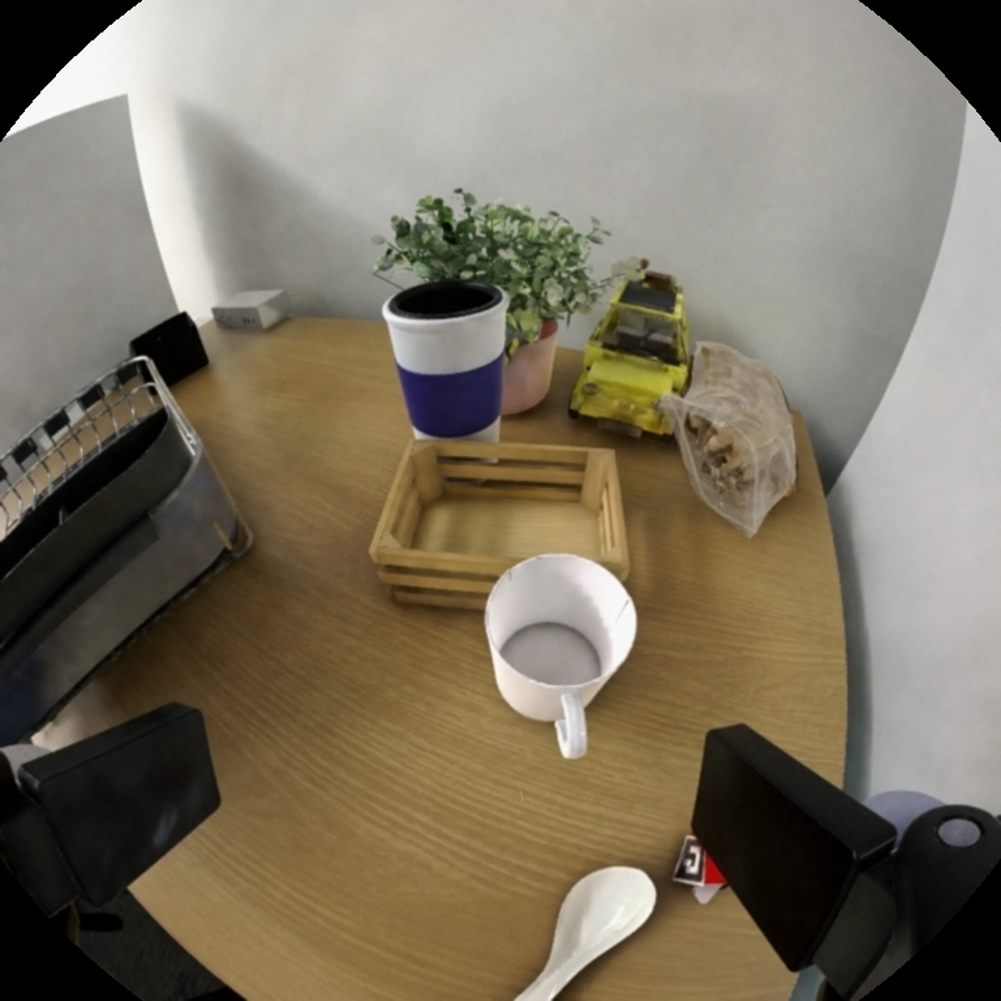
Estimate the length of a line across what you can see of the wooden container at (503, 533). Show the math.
Real size ≈ 15.6 cm
Edge pixels: (379, 520), (625, 532)
Apparent size = sqrt((625 - 379)^2 + (532 - 520)^2) = 246 px
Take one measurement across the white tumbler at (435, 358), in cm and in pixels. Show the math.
Real size ≈ 7.8 cm
Edge pixels: (395, 357), (504, 361)
Apparent size = sqrt((504 - 395)^2 + (361 - 357)^2) = 109 px
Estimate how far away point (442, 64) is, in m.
0.350
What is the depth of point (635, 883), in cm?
14.8
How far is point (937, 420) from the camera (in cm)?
24.4
